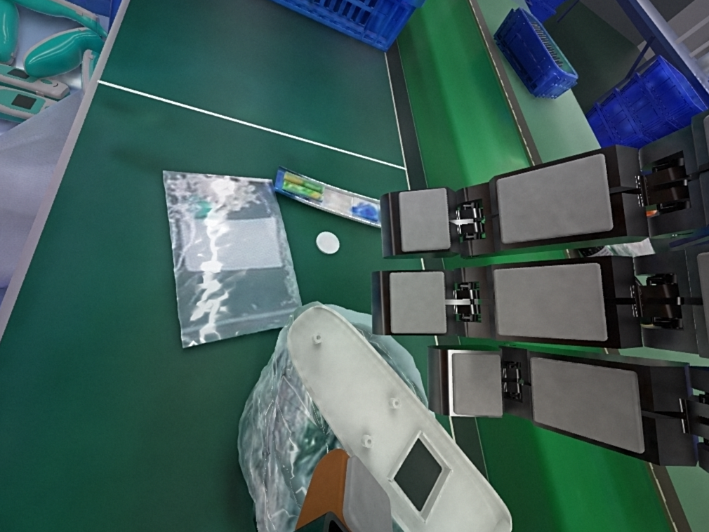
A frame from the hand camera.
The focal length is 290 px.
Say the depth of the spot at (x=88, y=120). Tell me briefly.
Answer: The range from the camera to the spot at (x=88, y=120) is 9.7 in.
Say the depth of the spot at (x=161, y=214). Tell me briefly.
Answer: The range from the camera to the spot at (x=161, y=214) is 9.6 in.
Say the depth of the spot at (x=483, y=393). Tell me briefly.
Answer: The range from the camera to the spot at (x=483, y=393) is 5.1 in.
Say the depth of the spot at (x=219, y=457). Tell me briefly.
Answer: The range from the camera to the spot at (x=219, y=457) is 7.8 in.
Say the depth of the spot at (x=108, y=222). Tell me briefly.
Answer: The range from the camera to the spot at (x=108, y=222) is 8.8 in.
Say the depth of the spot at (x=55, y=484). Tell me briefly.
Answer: The range from the camera to the spot at (x=55, y=484) is 6.2 in.
